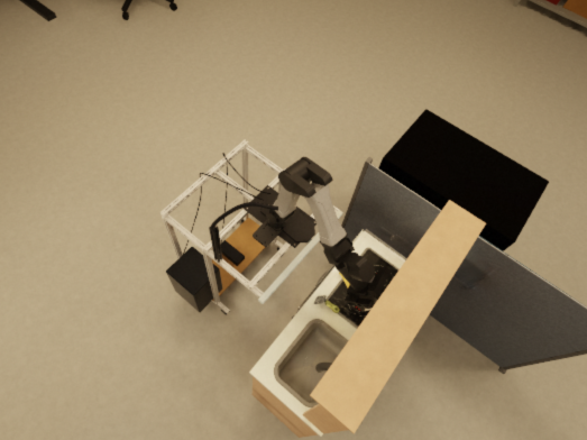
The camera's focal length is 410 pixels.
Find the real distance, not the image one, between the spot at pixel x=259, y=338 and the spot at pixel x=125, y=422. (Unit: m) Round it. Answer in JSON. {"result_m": 0.7}
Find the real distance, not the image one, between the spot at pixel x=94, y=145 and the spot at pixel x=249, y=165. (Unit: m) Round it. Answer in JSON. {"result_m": 0.9}
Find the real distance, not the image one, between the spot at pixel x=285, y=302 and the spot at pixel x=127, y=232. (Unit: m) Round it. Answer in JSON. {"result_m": 0.9}
